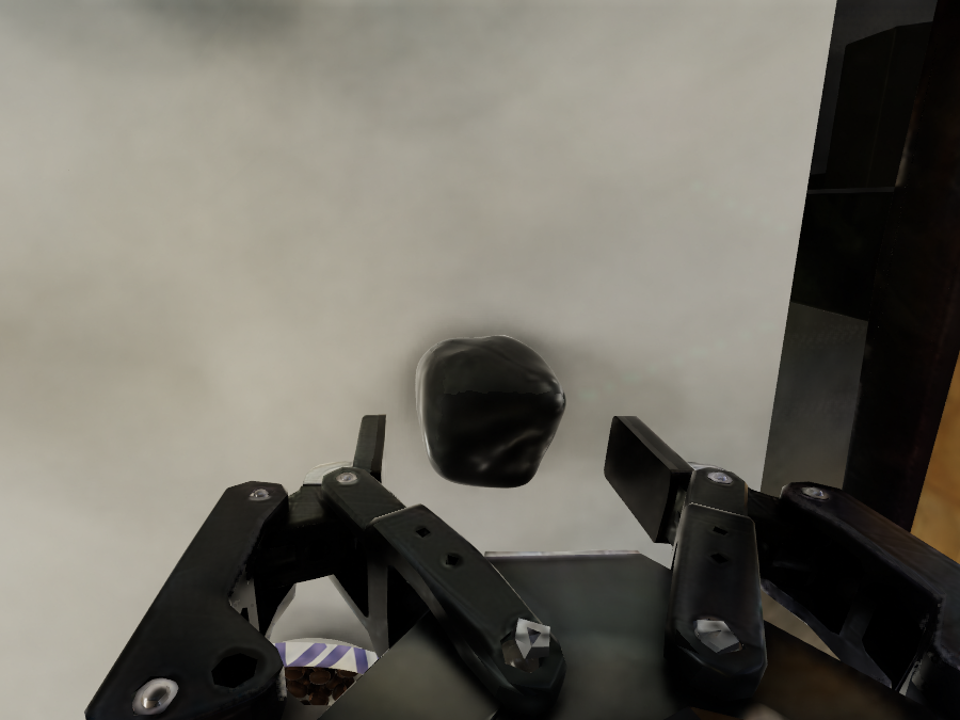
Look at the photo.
how far left-right is the spot at 714,67 relative to the hand Right 8.3 cm.
how far left-right is the spot at 942,416 relative to the hand Right 28.0 cm.
how far left-right is the spot at 769,419 relative to the hand Right 13.9 cm.
